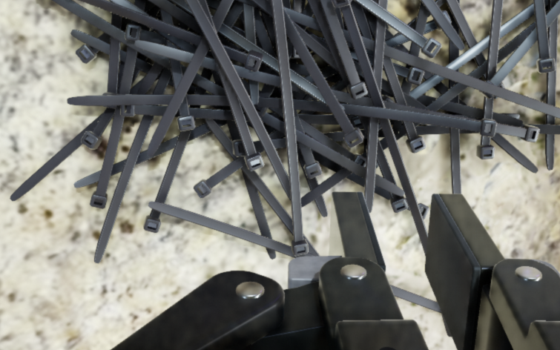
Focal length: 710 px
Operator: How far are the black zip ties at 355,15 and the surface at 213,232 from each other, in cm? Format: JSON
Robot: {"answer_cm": 12.5}
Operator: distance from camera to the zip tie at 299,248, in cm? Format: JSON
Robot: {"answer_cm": 34.0}
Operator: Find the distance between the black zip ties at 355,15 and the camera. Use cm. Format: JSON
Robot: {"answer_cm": 30.8}
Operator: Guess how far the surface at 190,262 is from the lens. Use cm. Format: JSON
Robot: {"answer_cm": 35.3}
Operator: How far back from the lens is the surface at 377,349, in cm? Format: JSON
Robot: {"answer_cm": 9.7}
